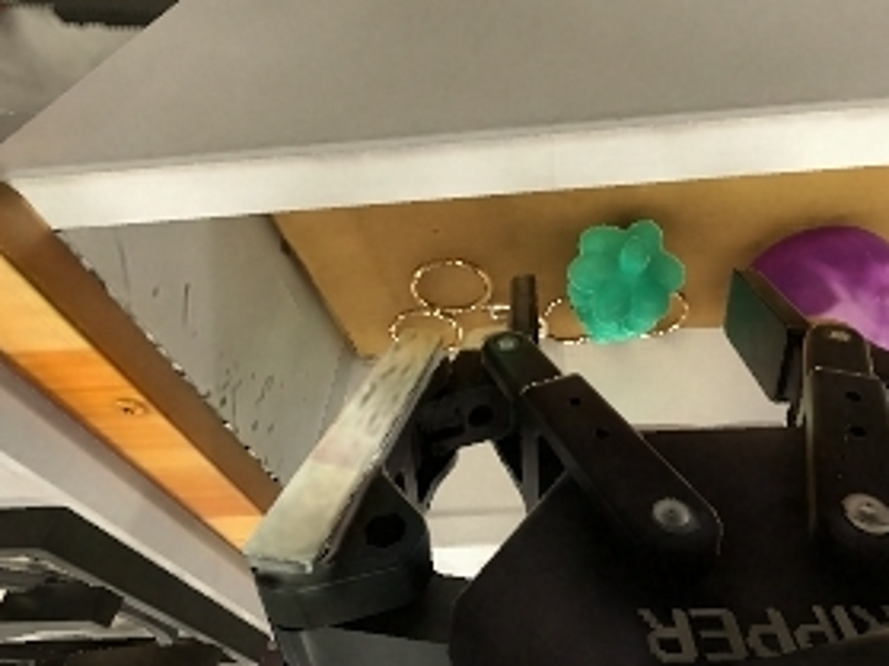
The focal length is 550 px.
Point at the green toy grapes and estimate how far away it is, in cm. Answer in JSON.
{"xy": [619, 262], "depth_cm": 19.1}
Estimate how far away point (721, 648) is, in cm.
6.3
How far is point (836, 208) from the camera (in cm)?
20.9
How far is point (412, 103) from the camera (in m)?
0.114
